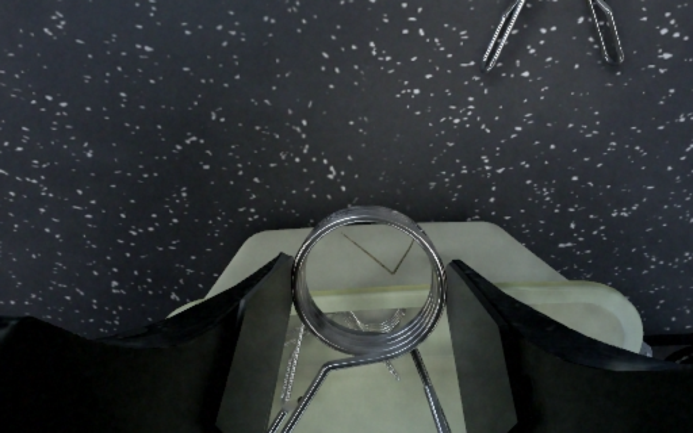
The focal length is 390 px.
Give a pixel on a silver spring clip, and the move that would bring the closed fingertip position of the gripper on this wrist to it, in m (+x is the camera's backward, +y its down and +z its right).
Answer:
(316,321), offset (-0.010, 0.027, -0.020)

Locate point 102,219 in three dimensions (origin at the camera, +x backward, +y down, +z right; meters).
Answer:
(-0.344, 0.003, -0.215)

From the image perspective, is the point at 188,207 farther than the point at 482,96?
Yes

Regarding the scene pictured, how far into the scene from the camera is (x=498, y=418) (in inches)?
3.51

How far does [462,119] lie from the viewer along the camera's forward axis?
319 millimetres

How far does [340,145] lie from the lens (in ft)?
1.063

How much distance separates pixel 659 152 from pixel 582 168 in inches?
2.56

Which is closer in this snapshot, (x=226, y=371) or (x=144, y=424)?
(x=144, y=424)

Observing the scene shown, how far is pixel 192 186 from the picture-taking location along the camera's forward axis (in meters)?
0.334

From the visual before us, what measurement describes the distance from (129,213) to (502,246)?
31.0 centimetres

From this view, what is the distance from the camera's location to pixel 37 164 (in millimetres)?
324

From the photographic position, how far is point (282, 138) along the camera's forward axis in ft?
1.053

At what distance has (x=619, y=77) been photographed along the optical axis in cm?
31.0

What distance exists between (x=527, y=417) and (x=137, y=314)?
1.282ft

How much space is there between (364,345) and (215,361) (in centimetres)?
8.2

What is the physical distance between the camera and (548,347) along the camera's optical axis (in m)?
0.073

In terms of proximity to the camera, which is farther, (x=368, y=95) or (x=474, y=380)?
(x=368, y=95)

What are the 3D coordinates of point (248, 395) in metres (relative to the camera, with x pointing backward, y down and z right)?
(-0.100, 0.046, -0.025)
